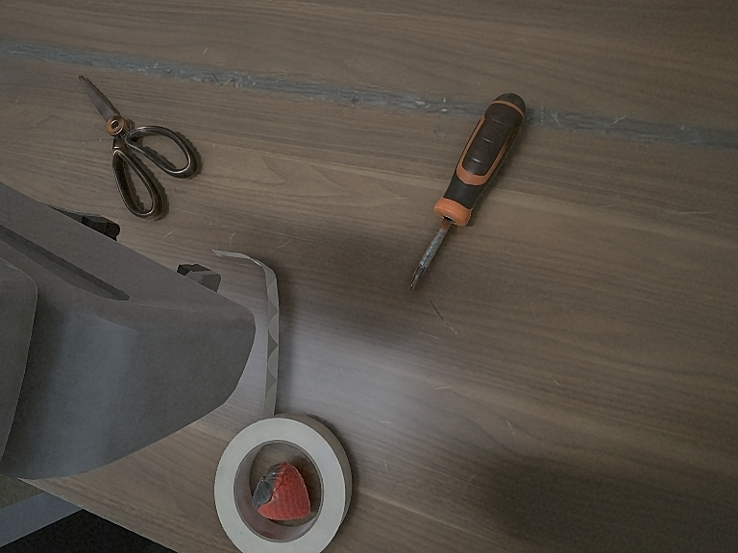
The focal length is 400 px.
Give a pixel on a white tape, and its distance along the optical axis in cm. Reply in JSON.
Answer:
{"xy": [305, 430], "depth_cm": 34.4}

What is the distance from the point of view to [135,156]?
0.451 metres

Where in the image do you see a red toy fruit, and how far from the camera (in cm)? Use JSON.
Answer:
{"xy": [291, 499], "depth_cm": 32.8}

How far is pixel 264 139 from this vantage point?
42.3 centimetres

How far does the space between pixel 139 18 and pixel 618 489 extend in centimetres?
68.7

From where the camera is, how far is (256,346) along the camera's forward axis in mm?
390

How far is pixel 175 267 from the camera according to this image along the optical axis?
42.0 centimetres

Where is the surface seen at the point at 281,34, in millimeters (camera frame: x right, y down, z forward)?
(-96, -265, 440)

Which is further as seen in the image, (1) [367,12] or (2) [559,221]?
(1) [367,12]

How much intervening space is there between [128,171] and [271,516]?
0.385 meters

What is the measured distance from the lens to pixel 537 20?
1.273 feet

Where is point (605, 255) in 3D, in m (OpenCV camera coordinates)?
(0.202, -0.018, 0.344)

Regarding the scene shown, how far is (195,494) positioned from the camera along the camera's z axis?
1.241 feet

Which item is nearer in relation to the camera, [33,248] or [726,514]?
[33,248]

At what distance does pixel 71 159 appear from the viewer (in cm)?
46.7

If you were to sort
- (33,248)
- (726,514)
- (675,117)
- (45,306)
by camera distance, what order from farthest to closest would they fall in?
(675,117) → (726,514) → (33,248) → (45,306)

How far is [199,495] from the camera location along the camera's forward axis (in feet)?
1.239

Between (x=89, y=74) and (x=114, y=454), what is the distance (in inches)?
21.17

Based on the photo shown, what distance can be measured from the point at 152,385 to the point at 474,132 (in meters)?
0.323
